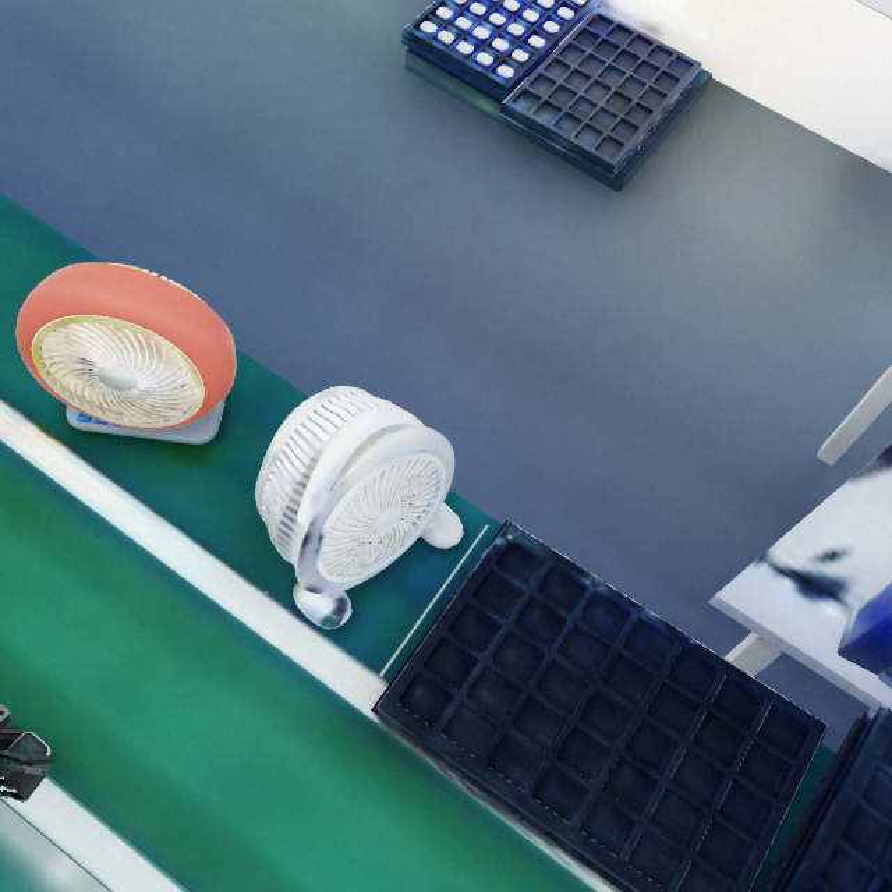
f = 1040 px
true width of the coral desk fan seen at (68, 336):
25.0 cm
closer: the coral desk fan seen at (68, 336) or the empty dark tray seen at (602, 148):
the coral desk fan
